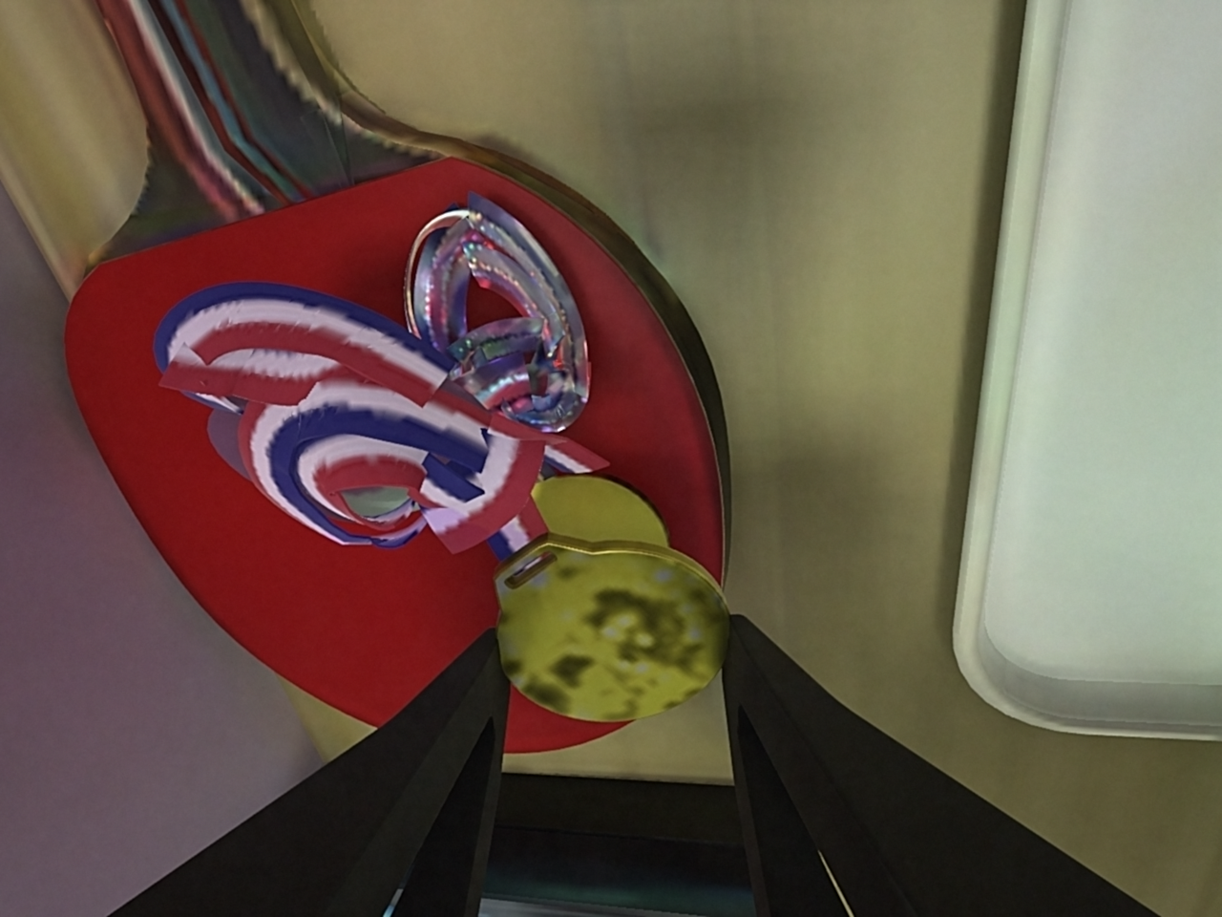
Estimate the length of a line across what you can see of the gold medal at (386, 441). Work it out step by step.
Physical size ≈ 9.7 cm
Edges: (193, 293), (706, 685)
Size in pixels = √((706 − 193)² + (685 − 293)²) = 646 px
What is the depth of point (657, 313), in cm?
12.7
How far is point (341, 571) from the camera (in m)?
0.174
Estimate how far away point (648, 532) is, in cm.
14.5
